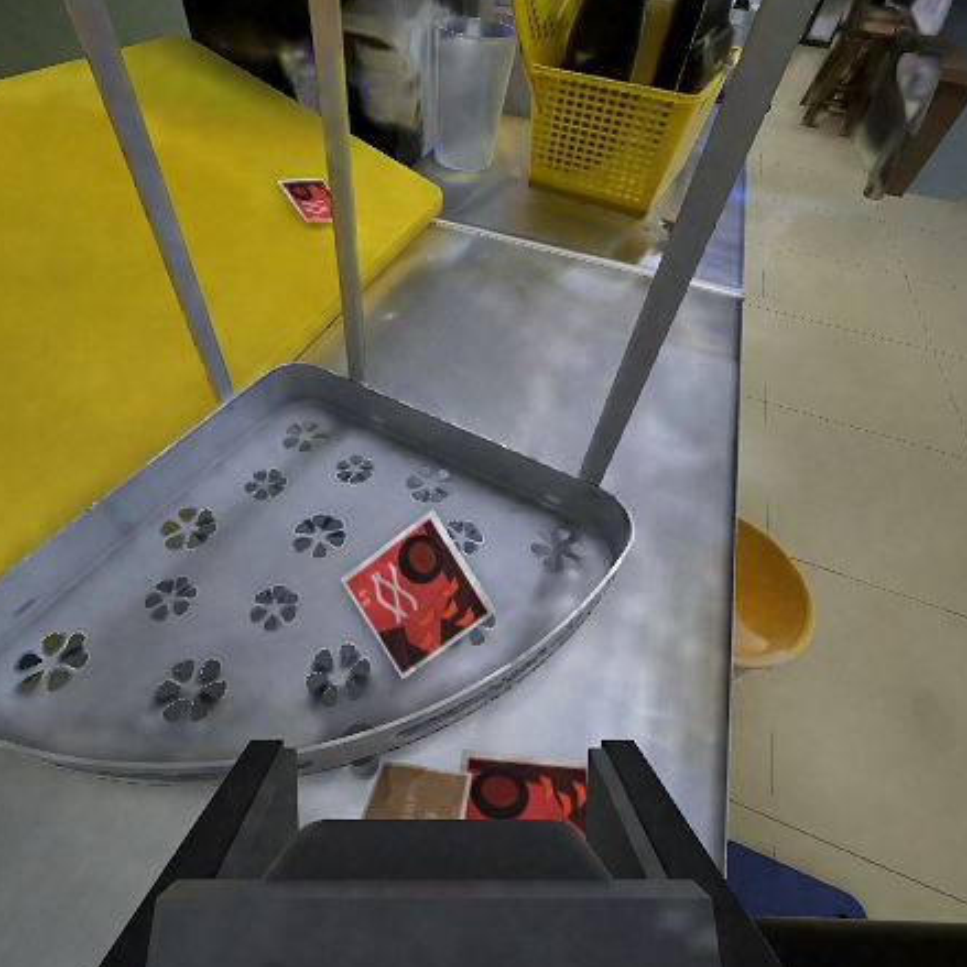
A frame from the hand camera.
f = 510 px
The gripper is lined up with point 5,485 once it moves 23.5 centimeters to the left and 4.4 centimeters up.
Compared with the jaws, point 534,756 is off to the right.
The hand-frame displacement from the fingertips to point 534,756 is 4.2 centimeters to the right, 7.8 centimeters down and 12.9 centimeters forward.
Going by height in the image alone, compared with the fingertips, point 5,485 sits higher.
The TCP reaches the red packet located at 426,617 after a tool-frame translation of 0.8 centimeters to the left, 1.4 centimeters down and 13.5 centimeters forward.
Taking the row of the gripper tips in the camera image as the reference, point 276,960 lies below it.
